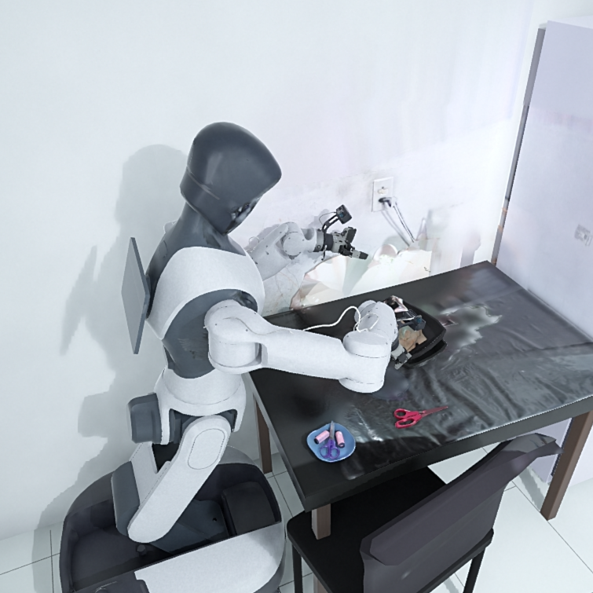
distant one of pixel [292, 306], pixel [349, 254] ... pixel [292, 306]
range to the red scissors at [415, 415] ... 1.62 m
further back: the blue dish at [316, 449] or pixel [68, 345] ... pixel [68, 345]
